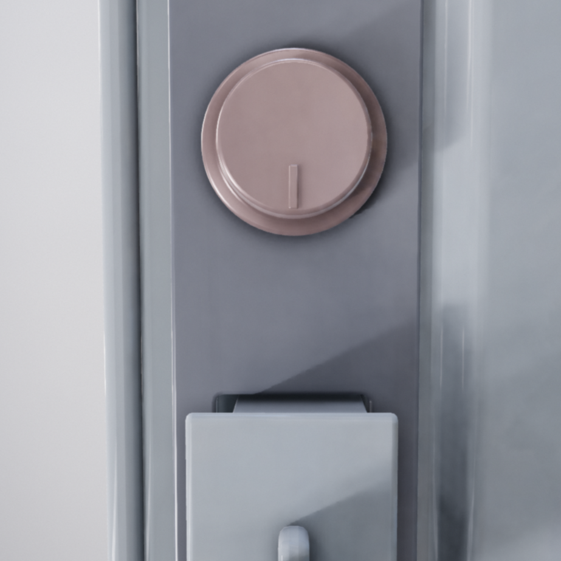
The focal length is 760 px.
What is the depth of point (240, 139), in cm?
18.7
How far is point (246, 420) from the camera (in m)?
0.17
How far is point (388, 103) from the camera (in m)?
0.20
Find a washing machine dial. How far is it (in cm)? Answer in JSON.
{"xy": [282, 172], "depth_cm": 18.8}
